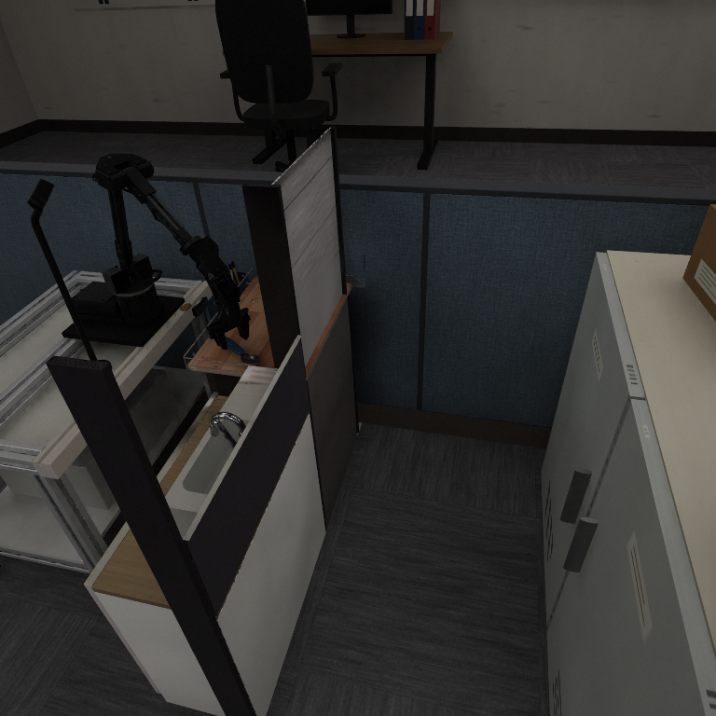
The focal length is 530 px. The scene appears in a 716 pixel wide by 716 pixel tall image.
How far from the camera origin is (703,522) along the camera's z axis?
1.891 ft

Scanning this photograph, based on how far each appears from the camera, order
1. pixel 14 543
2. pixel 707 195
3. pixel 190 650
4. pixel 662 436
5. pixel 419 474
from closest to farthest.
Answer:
pixel 662 436, pixel 190 650, pixel 707 195, pixel 14 543, pixel 419 474

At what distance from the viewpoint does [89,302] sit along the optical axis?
1.257 m

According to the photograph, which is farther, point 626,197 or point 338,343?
point 338,343

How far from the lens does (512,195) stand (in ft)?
3.889

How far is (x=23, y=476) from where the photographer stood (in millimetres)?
1260

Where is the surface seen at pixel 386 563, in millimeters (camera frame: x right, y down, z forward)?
(71, 515, 1339)

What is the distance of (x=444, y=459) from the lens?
160.0cm

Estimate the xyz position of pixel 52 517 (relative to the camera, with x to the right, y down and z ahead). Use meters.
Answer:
(-0.720, 0.377, 1.260)

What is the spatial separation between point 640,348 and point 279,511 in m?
0.692

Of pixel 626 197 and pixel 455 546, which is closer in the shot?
pixel 626 197

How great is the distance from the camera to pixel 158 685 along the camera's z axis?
3.481 ft

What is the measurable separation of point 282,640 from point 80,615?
51.3 cm

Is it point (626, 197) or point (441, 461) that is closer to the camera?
point (626, 197)

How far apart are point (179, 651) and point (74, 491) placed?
377mm

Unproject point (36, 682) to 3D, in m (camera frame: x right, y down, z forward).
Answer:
(-0.693, 0.701, 1.153)

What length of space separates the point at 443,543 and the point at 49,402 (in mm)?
987

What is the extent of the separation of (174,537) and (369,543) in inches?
32.25

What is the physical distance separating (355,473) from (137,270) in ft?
2.663

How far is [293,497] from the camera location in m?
1.102

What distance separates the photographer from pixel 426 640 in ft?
3.894

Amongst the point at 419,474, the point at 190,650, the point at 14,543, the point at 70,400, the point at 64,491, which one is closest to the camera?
the point at 70,400

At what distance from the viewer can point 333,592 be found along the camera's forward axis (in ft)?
4.217
